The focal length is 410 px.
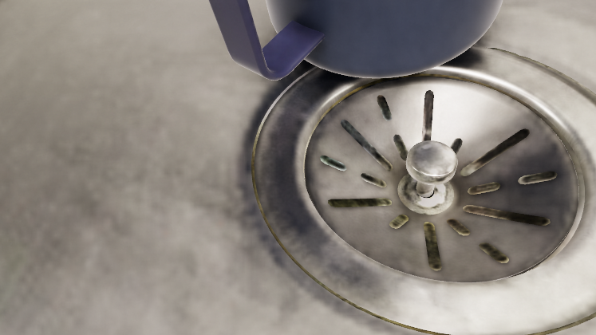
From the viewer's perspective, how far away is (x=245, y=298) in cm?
10.0

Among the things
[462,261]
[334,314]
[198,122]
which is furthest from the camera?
[198,122]

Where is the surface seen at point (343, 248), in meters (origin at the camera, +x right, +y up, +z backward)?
(0.012, -0.022, -0.112)

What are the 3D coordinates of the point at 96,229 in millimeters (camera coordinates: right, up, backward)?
(-56, -17, -115)

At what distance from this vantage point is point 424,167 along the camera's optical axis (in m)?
0.13

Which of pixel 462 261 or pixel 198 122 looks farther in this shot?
pixel 198 122

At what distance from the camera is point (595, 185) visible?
0.393 ft

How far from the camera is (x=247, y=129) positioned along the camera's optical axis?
14.1 centimetres

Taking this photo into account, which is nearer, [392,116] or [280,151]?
[280,151]

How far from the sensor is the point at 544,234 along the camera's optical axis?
0.384ft

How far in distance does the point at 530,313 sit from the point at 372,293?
0.118 feet

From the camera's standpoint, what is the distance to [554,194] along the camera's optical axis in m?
0.12

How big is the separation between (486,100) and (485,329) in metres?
0.09

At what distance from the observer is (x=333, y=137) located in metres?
0.15

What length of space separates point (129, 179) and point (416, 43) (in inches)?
3.87

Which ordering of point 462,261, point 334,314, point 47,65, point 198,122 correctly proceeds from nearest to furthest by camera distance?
point 334,314, point 462,261, point 198,122, point 47,65

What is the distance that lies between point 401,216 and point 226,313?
6.9 cm

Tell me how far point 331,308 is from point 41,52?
0.16m

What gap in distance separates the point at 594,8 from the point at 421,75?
6.9 cm

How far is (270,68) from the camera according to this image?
4.98 inches

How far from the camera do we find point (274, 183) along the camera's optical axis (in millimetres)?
128

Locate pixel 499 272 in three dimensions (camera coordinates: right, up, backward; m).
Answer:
(0.053, -0.028, -0.110)

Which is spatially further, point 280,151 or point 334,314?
point 280,151
